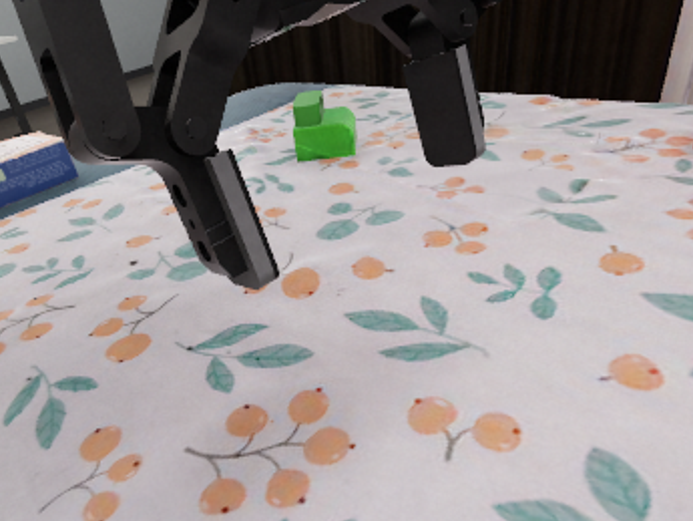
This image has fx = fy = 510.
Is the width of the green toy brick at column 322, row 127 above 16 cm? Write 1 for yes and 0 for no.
0
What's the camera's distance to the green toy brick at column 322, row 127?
Around 53.9 cm.
